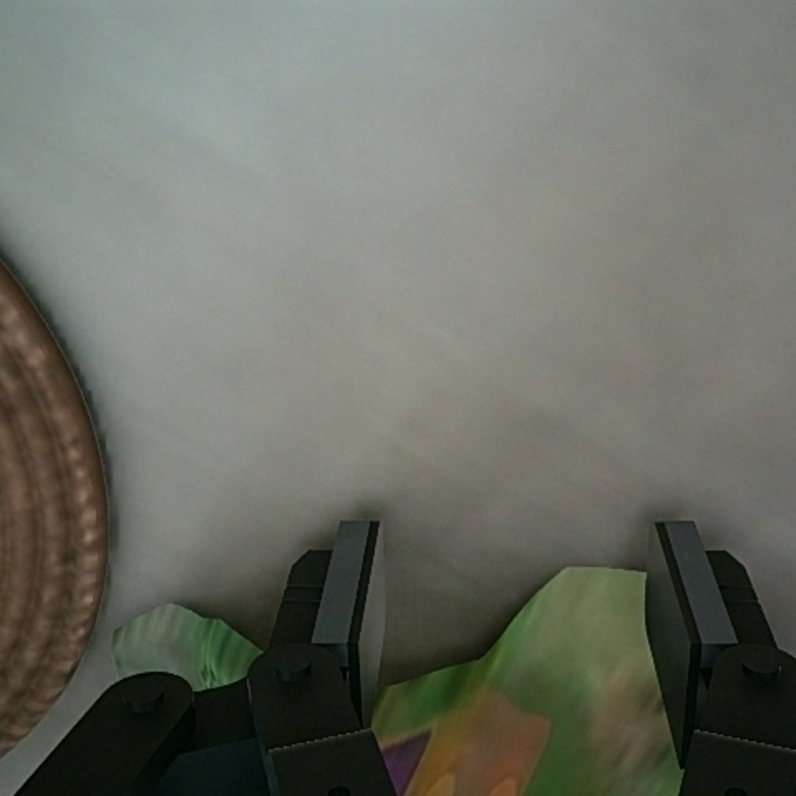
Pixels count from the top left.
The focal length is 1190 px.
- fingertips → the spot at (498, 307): 46 millimeters
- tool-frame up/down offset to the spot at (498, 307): up 44 millimeters
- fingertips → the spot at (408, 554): 23 millimeters
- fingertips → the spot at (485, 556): 15 millimeters
